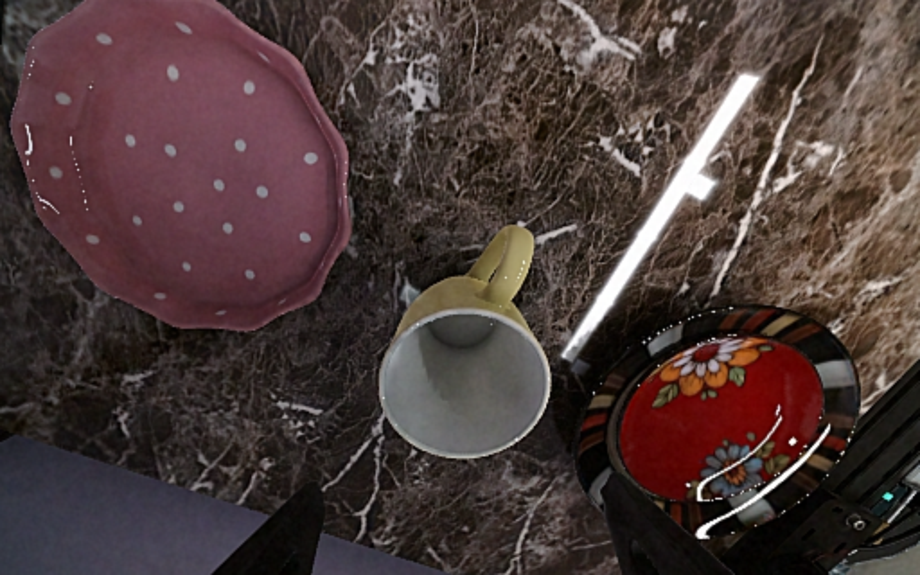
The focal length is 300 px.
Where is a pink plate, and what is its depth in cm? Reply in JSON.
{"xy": [257, 212], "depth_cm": 20.7}
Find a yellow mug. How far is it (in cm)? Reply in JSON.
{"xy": [478, 378], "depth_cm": 20.8}
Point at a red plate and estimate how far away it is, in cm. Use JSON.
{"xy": [748, 405], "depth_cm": 24.9}
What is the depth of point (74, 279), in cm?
22.9
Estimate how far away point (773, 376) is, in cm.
24.0
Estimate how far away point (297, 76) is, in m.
0.17
